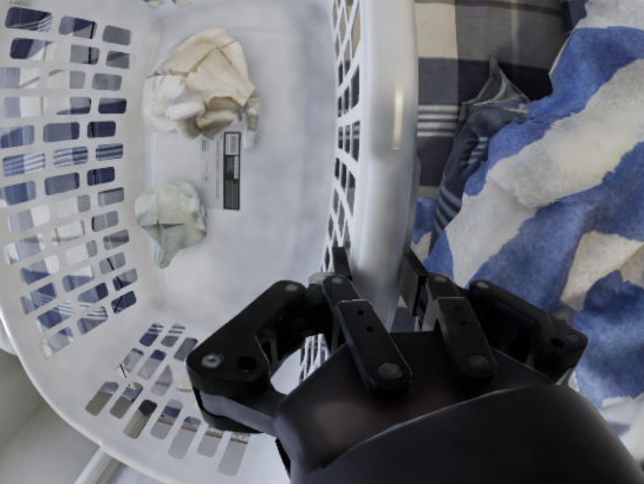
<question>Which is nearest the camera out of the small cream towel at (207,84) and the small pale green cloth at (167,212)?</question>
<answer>The small cream towel, it seems.</answer>
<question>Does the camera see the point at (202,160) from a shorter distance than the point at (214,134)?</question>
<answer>no</answer>
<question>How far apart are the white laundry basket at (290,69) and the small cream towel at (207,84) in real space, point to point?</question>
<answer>Best guess: 10.9 centimetres.</answer>
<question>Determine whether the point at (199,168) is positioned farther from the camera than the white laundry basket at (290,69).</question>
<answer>yes</answer>
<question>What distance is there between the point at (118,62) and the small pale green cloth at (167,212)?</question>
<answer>Roughly 28.0 centimetres.</answer>
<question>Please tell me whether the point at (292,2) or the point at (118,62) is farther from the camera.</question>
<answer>The point at (118,62) is further.</answer>
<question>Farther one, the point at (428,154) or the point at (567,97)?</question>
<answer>It would be the point at (428,154).</answer>
